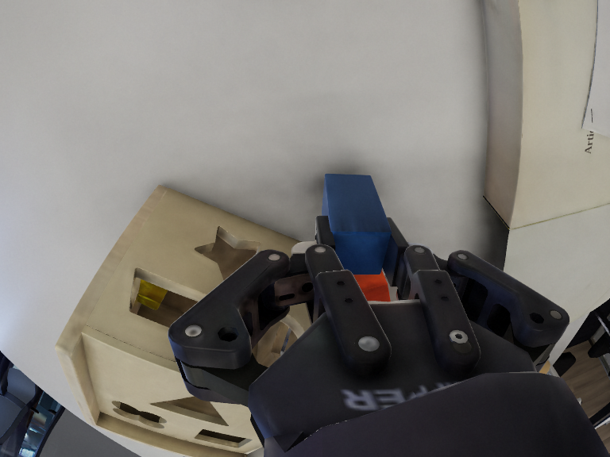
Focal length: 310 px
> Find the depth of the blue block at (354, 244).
about 151 mm
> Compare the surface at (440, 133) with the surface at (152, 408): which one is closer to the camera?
the surface at (152, 408)
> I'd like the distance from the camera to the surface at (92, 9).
about 133 mm
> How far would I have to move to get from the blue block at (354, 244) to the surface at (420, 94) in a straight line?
about 106 mm
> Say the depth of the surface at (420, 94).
about 174 mm
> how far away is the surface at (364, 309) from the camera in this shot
about 85 mm
